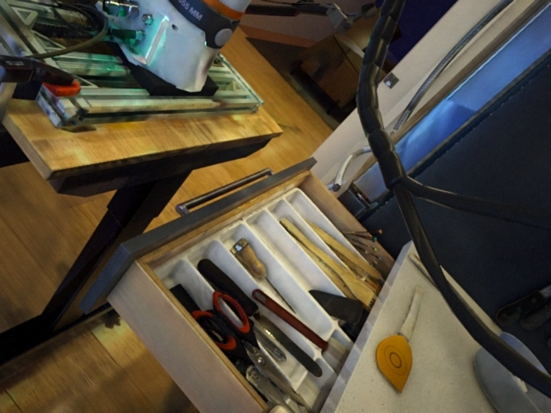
- depth check: the kitchen scissors at <232, 330> beyond the straight spatula at <214, 270>? (yes/no)
- No
- depth check: the open drawer at <129, 290> beyond the red long utensil at <332, 358>? (yes/no)
- No
- depth check: the spot at <6, 23> beyond the spot at <251, 196>? (yes/no)
- No
- depth check: the spot at <448, 269> beyond the spot at <34, 189>? (yes/no)
- No
- What distance separates the spot at <404, 299> from the camera? Report lengths in m. Answer in a sentence.
- The range from the camera to the spot at <404, 299> is 0.790 meters.
- Compute the depth of the spot at <250, 125> in camera coordinates. Report lengths in m. Answer in a sentence.
- In this image, the depth of the spot at <250, 125> is roughly 0.903 meters.
- From where this photo was taken, how far away is the spot at <345, 278>? Report lengths in m. Answer in a sentence.
- Judging by eye, the spot at <345, 278> is 0.905 meters from the camera.
- Give the 3D distance separating the red long utensil at <332, 358> and the open drawer at <129, 290>. Report lengths in m. Answer in a sentence.
- Taking depth into account, the red long utensil at <332, 358> and the open drawer at <129, 290> are 0.371 meters apart.
